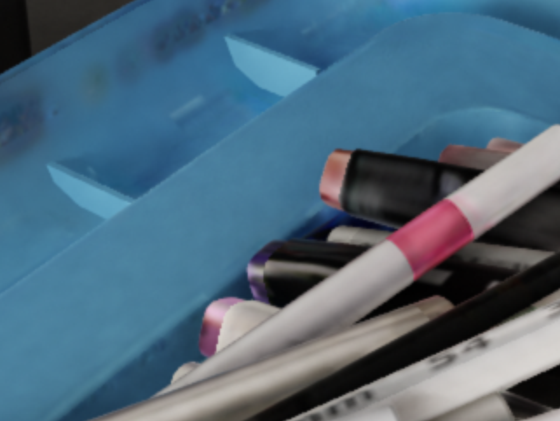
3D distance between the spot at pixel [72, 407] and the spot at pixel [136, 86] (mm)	103
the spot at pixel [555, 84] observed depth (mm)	369
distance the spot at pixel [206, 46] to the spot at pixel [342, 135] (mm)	49
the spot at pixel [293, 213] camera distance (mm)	329
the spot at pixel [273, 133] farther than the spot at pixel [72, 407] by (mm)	68
